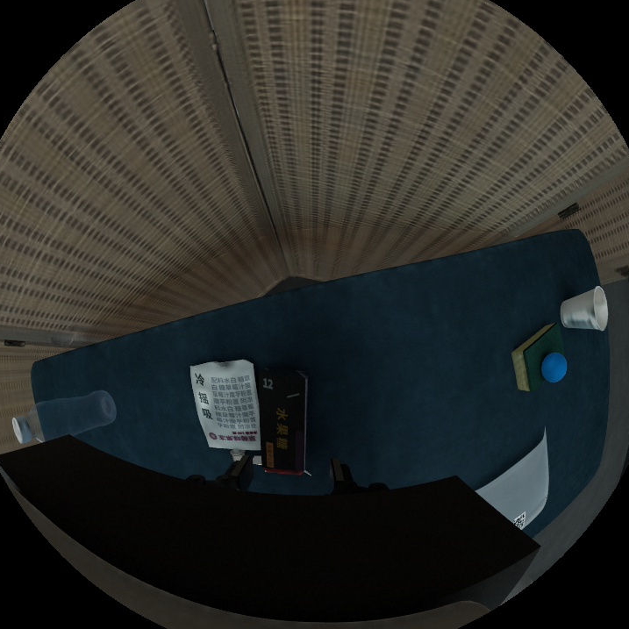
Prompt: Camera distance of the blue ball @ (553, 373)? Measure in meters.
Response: 0.220m

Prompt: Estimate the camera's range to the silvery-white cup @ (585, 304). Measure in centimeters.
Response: 22.4cm

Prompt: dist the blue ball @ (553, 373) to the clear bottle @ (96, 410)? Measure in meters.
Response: 0.650m

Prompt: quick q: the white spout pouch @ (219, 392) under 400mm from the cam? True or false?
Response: true

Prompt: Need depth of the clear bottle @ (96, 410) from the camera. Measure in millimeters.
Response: 228mm

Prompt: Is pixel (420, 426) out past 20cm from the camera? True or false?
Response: true

